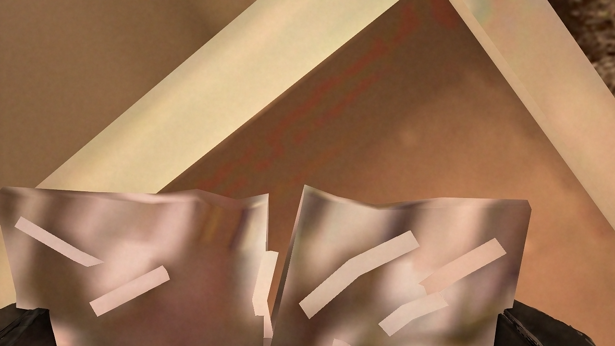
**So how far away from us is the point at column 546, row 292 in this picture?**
~21.9 centimetres

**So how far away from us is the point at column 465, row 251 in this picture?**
~9.5 centimetres

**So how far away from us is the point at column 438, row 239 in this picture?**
~9.5 centimetres

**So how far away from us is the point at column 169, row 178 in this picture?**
~13.9 centimetres

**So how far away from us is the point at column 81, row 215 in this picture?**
~9.4 centimetres

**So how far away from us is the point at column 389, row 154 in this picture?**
~21.0 centimetres

